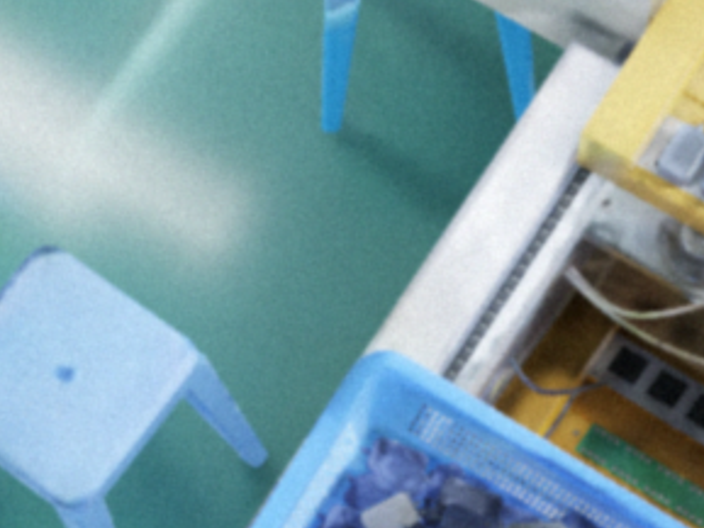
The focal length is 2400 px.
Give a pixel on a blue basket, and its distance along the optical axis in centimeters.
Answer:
(393, 502), 237.9 centimeters

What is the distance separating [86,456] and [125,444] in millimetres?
48

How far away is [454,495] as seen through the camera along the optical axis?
240.1 cm

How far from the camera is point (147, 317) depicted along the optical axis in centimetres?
287.5

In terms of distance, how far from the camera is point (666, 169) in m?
2.566

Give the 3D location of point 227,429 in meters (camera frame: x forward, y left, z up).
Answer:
(3.114, 0.161, -0.215)

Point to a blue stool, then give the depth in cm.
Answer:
(54, 427), 283.5 cm

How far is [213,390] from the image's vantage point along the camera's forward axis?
2.971 meters

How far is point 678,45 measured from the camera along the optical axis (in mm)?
2605

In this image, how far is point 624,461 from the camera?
296.3 cm

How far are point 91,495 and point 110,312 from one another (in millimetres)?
225

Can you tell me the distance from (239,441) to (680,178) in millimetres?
864

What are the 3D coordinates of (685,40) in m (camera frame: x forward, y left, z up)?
(2.606, -0.359, 0.241)

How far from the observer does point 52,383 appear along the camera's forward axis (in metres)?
2.853

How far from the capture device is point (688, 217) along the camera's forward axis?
102.72 inches
